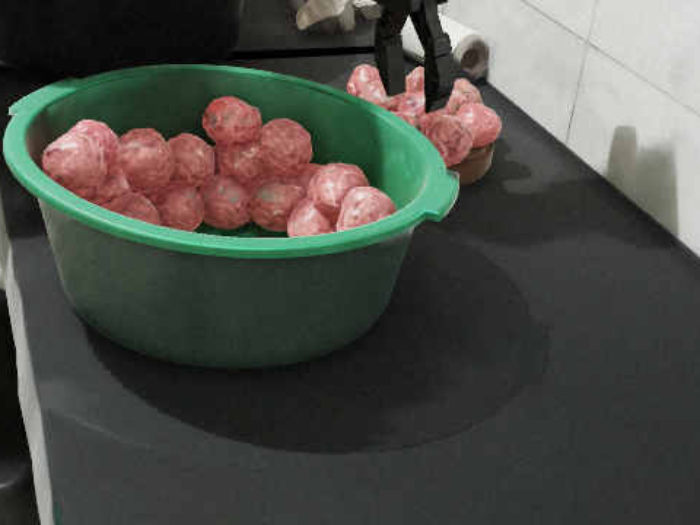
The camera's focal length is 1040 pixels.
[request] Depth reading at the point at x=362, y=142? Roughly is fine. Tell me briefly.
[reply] Estimated at 121 cm.
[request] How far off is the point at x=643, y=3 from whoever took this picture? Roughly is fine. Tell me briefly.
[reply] About 134 cm.
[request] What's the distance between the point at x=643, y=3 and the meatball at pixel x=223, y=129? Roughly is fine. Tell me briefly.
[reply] Roughly 57 cm.
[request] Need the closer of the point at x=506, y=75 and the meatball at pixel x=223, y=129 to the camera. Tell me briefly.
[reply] The meatball at pixel x=223, y=129 is the nearer one.
